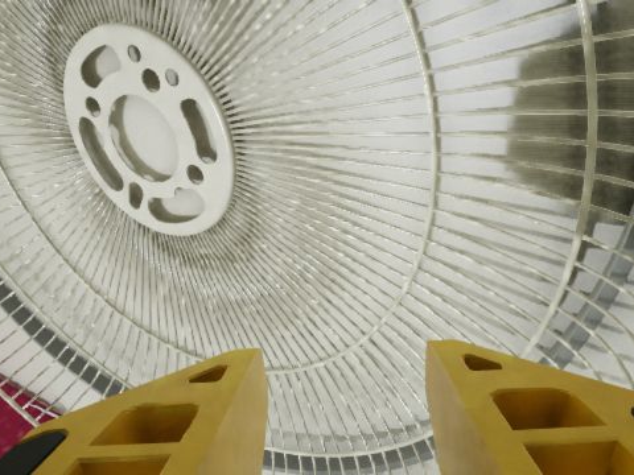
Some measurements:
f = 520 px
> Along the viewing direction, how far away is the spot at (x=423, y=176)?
Looks like 18.7 cm.
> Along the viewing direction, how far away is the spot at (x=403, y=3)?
Looks like 15.9 cm.
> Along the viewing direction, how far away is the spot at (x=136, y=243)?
Looks like 28.2 cm.
